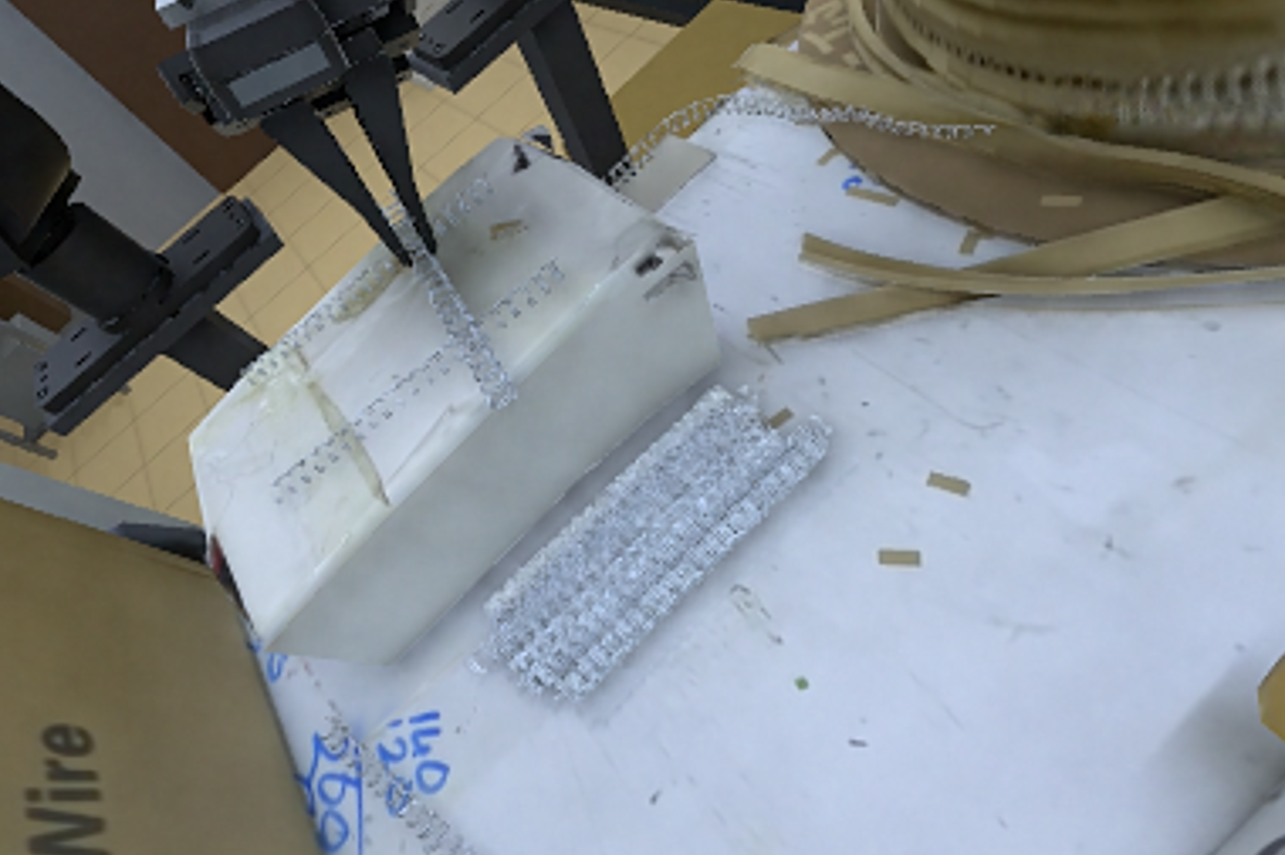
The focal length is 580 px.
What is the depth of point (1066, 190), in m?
0.306
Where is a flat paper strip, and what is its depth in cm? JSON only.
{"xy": [1107, 255], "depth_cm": 28.1}
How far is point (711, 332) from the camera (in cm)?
31.7
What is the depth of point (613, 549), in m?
0.304
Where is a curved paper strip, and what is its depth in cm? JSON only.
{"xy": [772, 69], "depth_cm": 43.0}
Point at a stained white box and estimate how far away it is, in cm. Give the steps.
Position in the image: (444, 522)
Edges: (230, 596), (648, 210)
Size in the image = √((648 - 230)² + (596 - 210)²) = 569 px
Actual size ≈ 26.3 cm
Depth = focal length · actual size / size in the image = 580 · 26.3 / 569 = 26.8 cm
